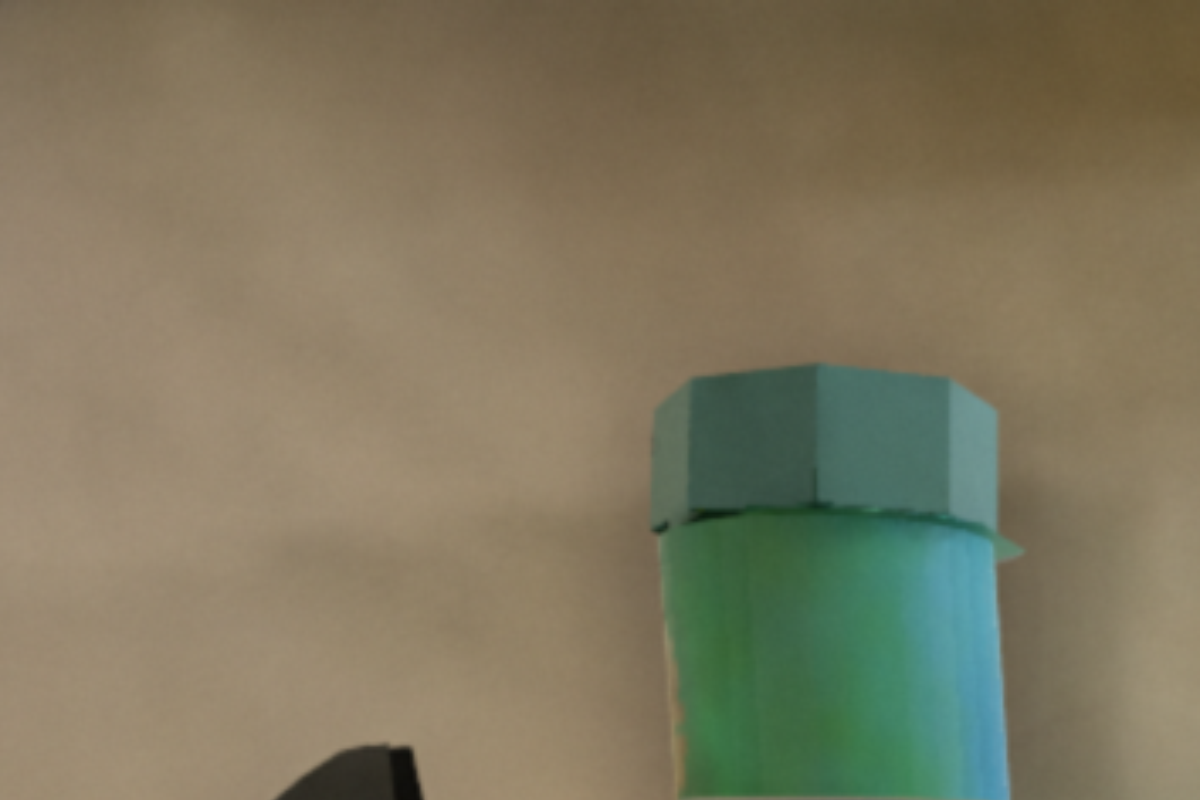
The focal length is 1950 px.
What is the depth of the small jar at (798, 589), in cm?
15.1
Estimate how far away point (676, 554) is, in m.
0.15
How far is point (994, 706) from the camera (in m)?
0.15
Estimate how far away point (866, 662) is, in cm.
14.5
